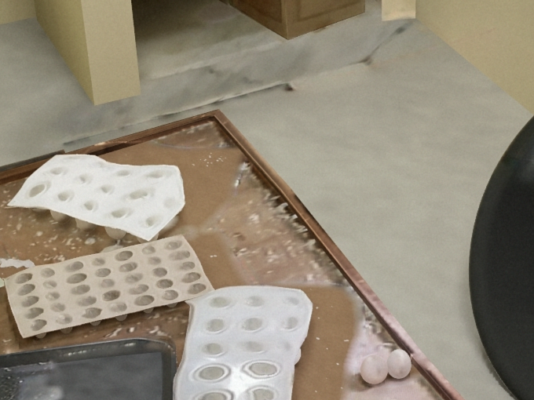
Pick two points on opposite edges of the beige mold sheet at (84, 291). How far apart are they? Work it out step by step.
Physical size ~ 31.4 cm
Edges: (11, 308), (200, 265)
Apparent size = sqrt((200 - 11)**2 + (308 - 265)**2) = 194 px
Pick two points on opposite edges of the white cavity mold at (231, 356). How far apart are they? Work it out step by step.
Physical size ~ 17.3 cm
Edges: (183, 350), (294, 365)
Apparent size = sqrt((294 - 183)**2 + (365 - 350)**2) = 112 px
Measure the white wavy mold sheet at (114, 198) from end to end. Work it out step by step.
Physical size ~ 29.5 cm
Edges: (22, 187), (182, 207)
Apparent size = sqrt((182 - 22)**2 + (207 - 187)**2) = 161 px
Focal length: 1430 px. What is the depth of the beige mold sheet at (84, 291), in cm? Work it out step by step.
Distance = focal length * physical size / apparent size = 1430 * 31.4 / 194 = 231.5 cm
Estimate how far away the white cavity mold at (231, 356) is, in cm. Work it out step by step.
Distance = focal length * physical size / apparent size = 1430 * 17.3 / 112 = 220.9 cm
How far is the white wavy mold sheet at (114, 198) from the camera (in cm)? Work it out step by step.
Distance = focal length * physical size / apparent size = 1430 * 29.5 / 161 = 262.0 cm
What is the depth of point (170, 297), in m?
2.31
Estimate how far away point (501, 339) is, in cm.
285.2
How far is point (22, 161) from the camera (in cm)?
282.5
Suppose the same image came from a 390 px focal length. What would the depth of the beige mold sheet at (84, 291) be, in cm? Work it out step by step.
Distance = focal length * physical size / apparent size = 390 * 31.4 / 194 = 63.1 cm
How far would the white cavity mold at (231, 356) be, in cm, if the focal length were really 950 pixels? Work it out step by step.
Distance = focal length * physical size / apparent size = 950 * 17.3 / 112 = 146.7 cm
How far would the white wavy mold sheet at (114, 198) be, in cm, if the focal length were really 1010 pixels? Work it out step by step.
Distance = focal length * physical size / apparent size = 1010 * 29.5 / 161 = 185.1 cm
